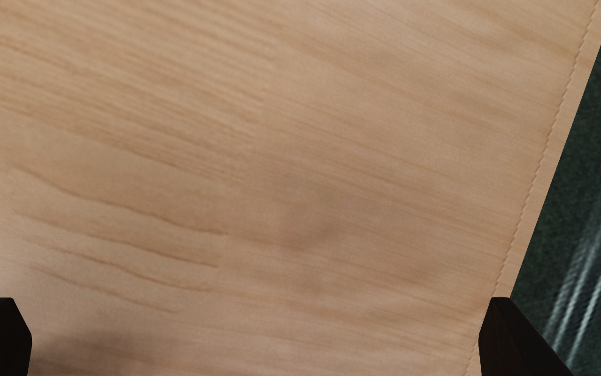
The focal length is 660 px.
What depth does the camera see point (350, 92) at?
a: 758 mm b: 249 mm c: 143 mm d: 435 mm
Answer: b: 249 mm
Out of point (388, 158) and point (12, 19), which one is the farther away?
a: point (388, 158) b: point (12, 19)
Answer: a: point (388, 158)
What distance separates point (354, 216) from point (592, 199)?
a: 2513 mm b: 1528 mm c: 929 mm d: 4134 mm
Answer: c: 929 mm
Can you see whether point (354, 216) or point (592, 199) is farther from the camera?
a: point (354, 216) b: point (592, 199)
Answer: b: point (592, 199)
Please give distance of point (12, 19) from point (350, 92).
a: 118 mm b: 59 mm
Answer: a: 118 mm
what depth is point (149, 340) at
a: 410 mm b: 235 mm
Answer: b: 235 mm
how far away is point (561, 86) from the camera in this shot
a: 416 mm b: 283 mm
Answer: b: 283 mm
